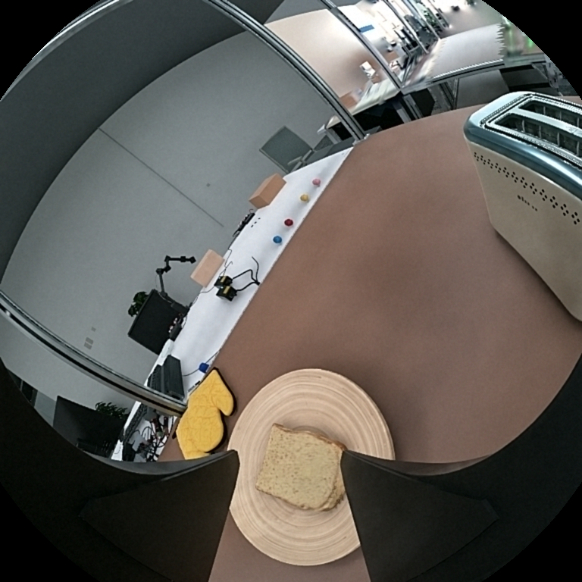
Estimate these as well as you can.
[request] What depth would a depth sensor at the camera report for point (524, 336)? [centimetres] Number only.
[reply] 18.2
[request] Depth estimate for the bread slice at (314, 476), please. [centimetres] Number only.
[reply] 23.6
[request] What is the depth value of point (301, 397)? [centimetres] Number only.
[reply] 34.6
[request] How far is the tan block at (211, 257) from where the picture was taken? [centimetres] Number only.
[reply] 116.0
